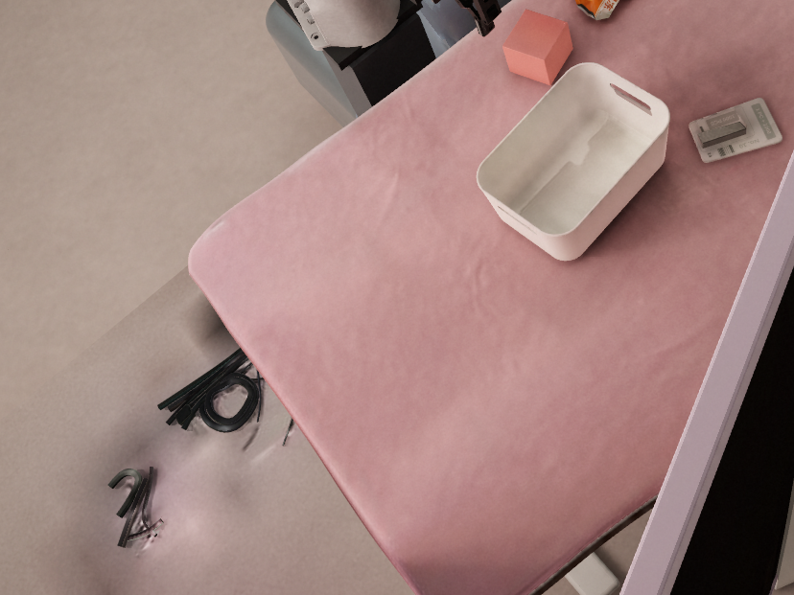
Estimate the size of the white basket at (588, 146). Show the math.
Physical span ≈ 25.7 cm
Edges: (514, 228), (640, 87)
Span in the image = √((640 - 514)² + (228 - 87)²) = 189 px
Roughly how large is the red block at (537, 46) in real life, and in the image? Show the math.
Physical span ≈ 9.6 cm
Edges: (527, 77), (548, 16)
Span in the image = √((548 - 527)² + (77 - 16)²) = 65 px
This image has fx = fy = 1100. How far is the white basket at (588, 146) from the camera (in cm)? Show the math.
Distance from the camera = focal length × physical span / span in the image = 1100 × 25.7 / 189 = 149.6 cm
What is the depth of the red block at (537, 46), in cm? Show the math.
Distance from the camera = focal length × physical span / span in the image = 1100 × 9.6 / 65 = 162.5 cm
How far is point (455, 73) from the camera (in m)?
1.71
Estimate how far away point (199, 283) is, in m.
1.66
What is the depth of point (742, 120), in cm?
153.0
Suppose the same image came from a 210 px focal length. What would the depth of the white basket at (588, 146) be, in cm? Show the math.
Distance from the camera = focal length × physical span / span in the image = 210 × 25.7 / 189 = 28.6 cm
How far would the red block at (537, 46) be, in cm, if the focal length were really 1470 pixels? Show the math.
Distance from the camera = focal length × physical span / span in the image = 1470 × 9.6 / 65 = 217.1 cm
